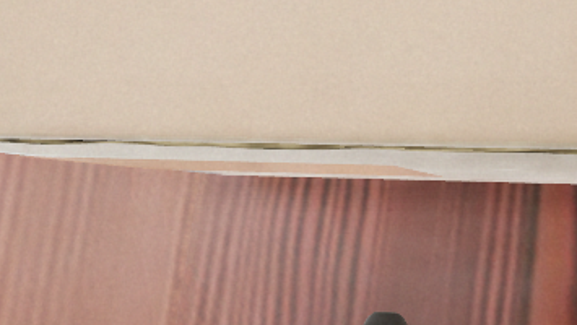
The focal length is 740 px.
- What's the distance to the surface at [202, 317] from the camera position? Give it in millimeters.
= 212
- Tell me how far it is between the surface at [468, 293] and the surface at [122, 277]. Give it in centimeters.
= 10
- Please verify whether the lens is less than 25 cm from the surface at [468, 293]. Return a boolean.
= true
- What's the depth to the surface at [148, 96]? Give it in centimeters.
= 9
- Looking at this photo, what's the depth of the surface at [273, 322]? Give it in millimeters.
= 203
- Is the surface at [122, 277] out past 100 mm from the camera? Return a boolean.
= true
